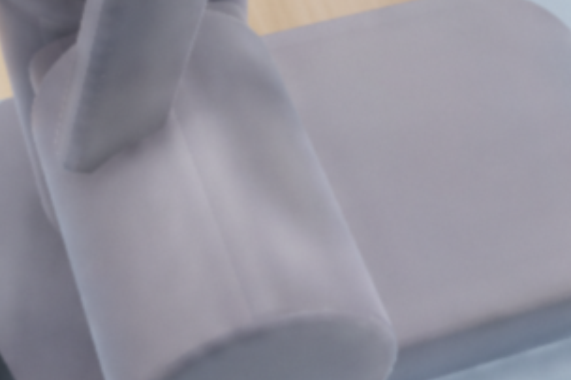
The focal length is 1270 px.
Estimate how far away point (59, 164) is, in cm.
11.6
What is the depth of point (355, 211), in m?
0.159
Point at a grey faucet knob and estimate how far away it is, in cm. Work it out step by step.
Location: (215, 155)
Edges: (50, 194), (300, 117)
Size in the image = √((300 - 50)² + (194 - 117)²) = 262 px
Physical size ≈ 2.4 cm
Depth = focal length × physical size / size in the image = 1270 × 2.4 / 262 = 11.6 cm
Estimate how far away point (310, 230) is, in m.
0.107
